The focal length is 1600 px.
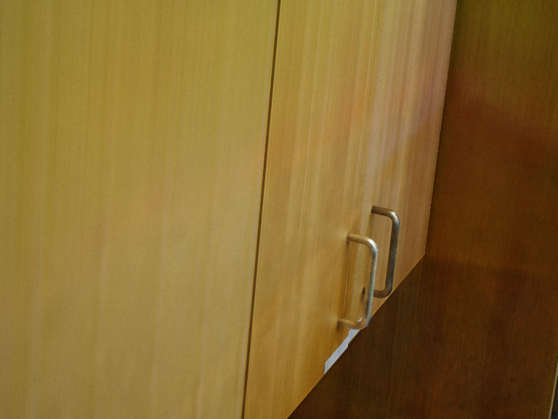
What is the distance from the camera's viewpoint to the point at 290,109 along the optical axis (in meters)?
1.385

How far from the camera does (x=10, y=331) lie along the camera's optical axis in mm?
980

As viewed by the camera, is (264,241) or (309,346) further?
(309,346)

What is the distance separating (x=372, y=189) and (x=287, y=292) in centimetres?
25.3

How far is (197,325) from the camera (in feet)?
4.223

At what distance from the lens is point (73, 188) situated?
40.17 inches

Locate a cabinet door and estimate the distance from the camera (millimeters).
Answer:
[322, 63], 1441 millimeters

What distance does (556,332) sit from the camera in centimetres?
196.7

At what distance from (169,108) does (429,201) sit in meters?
0.862

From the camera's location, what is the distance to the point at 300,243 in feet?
4.894

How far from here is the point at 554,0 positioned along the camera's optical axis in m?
1.839

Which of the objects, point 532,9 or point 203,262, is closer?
point 203,262

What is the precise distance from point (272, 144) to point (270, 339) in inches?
8.05

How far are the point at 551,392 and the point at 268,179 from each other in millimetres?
760

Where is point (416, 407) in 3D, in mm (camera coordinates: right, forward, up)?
(178, 2071, -256)

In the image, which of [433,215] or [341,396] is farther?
[341,396]

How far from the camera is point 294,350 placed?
5.072 ft

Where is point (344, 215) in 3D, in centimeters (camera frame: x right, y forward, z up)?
(6.6, 161.2, -0.6)
